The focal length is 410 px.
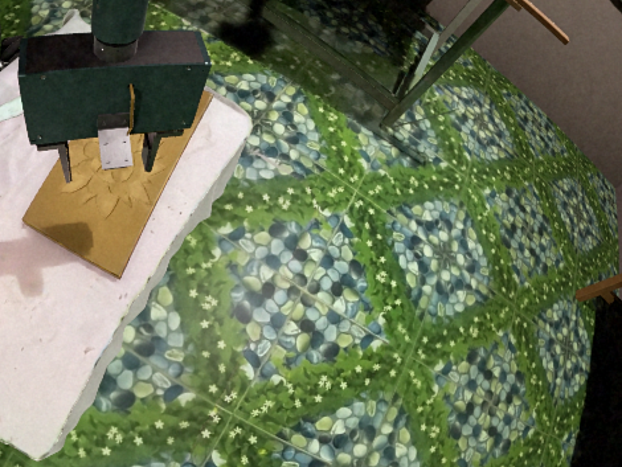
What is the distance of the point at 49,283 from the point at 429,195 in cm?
131.0

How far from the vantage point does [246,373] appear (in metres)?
1.022

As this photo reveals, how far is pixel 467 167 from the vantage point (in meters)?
1.658

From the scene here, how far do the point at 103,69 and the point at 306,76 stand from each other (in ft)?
4.323

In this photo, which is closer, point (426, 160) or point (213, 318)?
point (213, 318)

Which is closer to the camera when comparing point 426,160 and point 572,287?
point 426,160

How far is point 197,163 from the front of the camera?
66.1 cm

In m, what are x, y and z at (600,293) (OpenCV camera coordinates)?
(1.340, 0.307, 1.577)

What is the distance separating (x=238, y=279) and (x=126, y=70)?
0.878 m

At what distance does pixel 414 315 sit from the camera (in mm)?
1289

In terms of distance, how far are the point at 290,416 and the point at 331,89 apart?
3.760 ft

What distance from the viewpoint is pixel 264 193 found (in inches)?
48.26

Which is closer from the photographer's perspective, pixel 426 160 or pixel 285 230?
pixel 285 230

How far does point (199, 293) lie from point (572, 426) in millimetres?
1636

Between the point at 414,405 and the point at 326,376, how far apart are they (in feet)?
1.043

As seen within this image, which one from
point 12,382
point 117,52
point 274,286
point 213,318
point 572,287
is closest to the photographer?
point 117,52

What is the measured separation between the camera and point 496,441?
1246mm

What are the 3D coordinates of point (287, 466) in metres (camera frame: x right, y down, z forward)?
(-0.054, 0.619, 0.972)

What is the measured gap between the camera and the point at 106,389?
86.6cm

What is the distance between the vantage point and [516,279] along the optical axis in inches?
60.90

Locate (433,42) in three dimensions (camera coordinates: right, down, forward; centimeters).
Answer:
(58.1, -87.3, 171.1)

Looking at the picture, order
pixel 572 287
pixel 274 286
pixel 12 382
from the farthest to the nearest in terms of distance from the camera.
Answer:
1. pixel 572 287
2. pixel 274 286
3. pixel 12 382

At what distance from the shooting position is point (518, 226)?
5.465 feet
